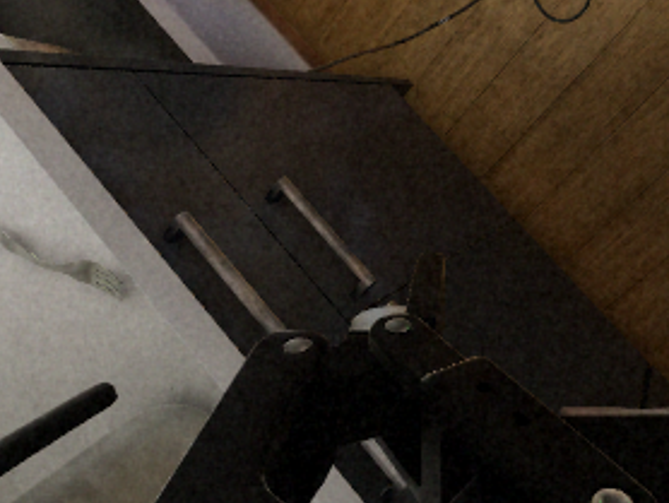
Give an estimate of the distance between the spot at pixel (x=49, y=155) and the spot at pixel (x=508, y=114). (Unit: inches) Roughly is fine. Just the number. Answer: 36
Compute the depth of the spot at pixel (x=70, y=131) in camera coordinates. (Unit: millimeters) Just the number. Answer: 655
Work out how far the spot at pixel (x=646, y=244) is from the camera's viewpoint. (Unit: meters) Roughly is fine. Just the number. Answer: 1.09
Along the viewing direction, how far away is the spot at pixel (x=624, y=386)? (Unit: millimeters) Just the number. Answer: 926
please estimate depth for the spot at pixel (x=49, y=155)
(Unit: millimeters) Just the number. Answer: 590
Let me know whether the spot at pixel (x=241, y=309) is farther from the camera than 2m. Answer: No
